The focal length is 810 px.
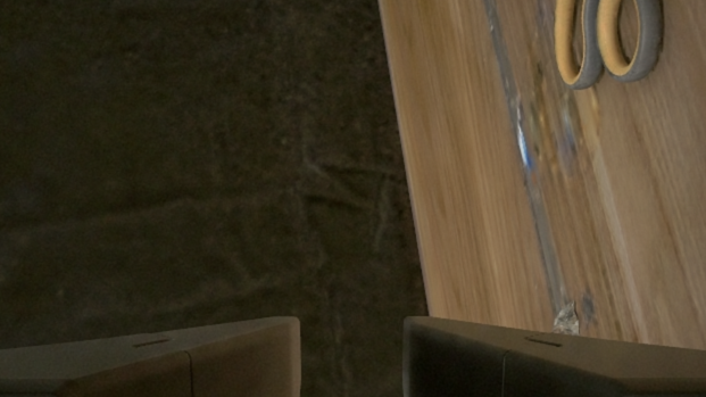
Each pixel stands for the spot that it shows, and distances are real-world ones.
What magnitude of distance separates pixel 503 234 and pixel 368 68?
0.34 metres

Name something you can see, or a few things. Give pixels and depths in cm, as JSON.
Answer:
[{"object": "scissors", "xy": [605, 33], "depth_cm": 39.3}]

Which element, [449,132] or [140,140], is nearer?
[449,132]

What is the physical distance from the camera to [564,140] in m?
0.46

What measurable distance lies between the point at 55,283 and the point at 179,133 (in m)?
0.18

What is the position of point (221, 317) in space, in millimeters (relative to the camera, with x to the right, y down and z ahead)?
(-118, 106, 722)

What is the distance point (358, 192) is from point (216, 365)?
0.72 m

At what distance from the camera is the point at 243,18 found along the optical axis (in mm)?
854

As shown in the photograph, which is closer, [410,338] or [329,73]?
[410,338]

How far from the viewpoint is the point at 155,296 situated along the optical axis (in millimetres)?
721

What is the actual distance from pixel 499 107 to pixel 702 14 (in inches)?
8.58

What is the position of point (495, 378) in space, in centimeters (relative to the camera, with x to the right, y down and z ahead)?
(1.2, 1.5, 6.6)

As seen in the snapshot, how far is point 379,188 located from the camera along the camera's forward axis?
794mm

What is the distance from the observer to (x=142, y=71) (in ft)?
2.65

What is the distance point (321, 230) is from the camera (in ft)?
2.52

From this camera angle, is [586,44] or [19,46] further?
[19,46]

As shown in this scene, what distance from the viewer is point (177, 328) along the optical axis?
712mm

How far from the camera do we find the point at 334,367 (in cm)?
71.7
